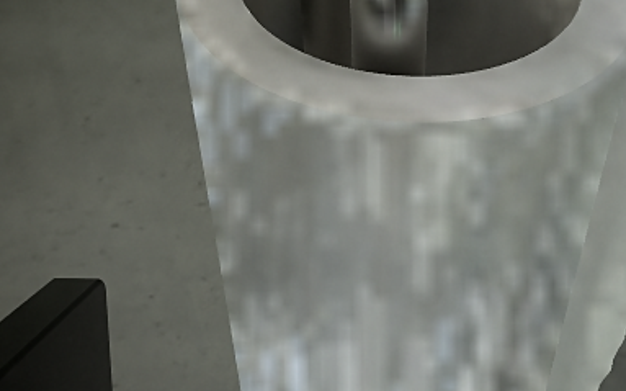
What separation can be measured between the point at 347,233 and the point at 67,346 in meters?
0.038

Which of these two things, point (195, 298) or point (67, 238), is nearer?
point (195, 298)

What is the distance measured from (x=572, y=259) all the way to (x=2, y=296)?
1.262ft

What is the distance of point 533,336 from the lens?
0.424ft

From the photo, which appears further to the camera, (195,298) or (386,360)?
(195,298)

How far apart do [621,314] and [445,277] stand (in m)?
0.078

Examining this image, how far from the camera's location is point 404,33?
0.098m

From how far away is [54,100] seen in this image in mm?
562

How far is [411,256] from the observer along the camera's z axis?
0.351 feet

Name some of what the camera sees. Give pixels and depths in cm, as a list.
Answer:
- white paper towel roll (613, 72): 9.9 cm

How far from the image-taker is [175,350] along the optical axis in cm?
43.1

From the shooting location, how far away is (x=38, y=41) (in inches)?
23.80

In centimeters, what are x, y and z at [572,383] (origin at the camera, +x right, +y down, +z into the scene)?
(5.7, 4.1, 19.7)

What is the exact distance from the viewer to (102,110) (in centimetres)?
55.4

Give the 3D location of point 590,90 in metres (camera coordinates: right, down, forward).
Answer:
(0.030, -0.011, 0.097)

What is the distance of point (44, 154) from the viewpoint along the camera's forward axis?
52.9cm
